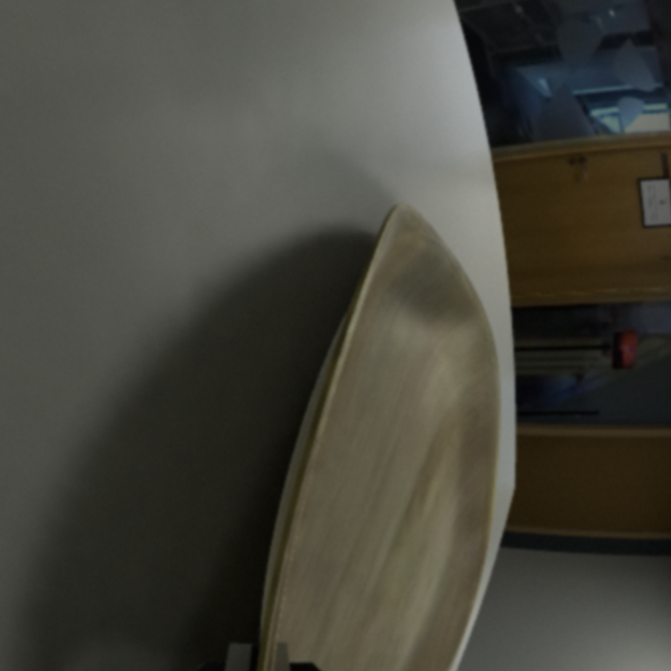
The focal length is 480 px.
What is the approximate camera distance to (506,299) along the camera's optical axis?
1.781ft

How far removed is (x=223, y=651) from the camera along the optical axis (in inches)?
4.11

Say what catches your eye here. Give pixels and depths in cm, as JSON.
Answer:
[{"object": "brown plate", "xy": [355, 531], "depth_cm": 16.2}]

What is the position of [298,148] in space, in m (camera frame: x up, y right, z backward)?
(0.058, -0.011, -0.142)

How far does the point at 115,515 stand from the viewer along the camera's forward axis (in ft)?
0.263

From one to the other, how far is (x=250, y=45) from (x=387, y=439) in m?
0.150

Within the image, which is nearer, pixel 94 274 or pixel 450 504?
pixel 94 274

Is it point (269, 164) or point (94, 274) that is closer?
point (94, 274)

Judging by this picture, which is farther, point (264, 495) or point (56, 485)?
point (264, 495)

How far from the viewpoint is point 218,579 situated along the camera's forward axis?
105 millimetres

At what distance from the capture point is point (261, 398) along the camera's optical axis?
0.123 meters

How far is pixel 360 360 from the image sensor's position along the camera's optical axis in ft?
0.536

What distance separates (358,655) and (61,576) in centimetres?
14.5

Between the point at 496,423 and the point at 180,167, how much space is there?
0.250 metres

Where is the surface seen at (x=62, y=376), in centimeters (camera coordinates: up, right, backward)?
(-0.7, -4.6, -7.2)

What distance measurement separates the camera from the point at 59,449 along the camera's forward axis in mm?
71

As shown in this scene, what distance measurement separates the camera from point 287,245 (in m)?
0.135

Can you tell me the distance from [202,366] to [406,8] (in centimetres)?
29.4
